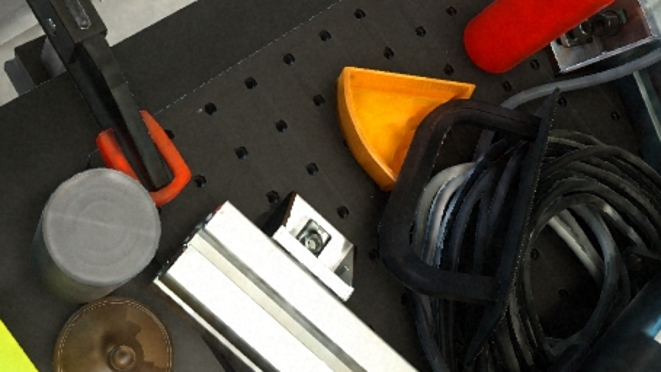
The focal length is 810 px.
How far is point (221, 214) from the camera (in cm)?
32.5
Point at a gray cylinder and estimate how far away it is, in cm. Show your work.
Position in the image: (90, 231)
Edge pixels: (51, 194), (133, 276)
Apparent size = √((133 − 51)² + (276 − 194)²) = 116 px
Actual size ≈ 4.2 cm
Distance from the camera = focal length × actual size ÷ apparent size = 810 × 4.2 ÷ 116 = 29.3 cm
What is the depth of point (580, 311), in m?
0.415
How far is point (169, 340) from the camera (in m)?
0.350
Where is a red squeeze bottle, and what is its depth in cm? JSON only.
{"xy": [490, 38], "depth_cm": 41.8}
